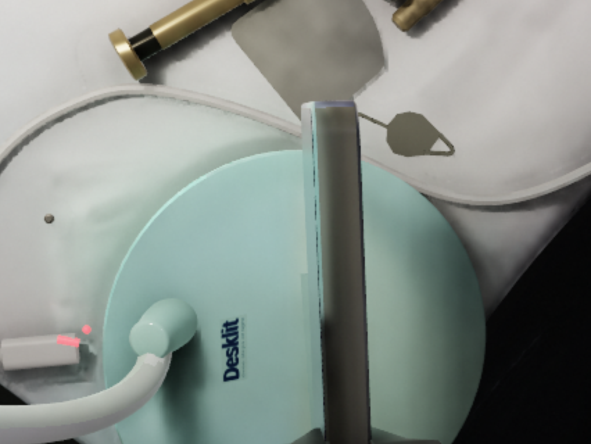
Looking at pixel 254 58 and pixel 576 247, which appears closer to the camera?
pixel 254 58

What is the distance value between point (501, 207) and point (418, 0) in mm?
71

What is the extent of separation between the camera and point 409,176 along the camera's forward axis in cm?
33.3

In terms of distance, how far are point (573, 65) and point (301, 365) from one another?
5.04 inches

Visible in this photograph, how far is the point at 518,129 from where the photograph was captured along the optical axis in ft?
1.11

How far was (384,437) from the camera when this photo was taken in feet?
0.67

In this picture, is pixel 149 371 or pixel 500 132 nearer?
pixel 149 371

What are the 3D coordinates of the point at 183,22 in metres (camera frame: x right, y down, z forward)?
(-0.033, -0.060, 0.317)

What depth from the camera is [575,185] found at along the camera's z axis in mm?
343

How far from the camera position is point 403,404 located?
32.8cm

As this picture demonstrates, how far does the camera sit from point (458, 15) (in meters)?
0.33

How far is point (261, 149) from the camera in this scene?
33.3 centimetres

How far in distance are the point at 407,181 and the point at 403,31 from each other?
4.6 centimetres

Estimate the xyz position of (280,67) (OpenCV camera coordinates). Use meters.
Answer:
(-0.005, -0.048, 0.329)

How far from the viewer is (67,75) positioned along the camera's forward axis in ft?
1.07

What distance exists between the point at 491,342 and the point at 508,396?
70mm

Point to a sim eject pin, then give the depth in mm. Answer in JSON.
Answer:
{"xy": [419, 138], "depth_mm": 335}

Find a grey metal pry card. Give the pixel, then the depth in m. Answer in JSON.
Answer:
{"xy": [333, 53], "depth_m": 0.330}
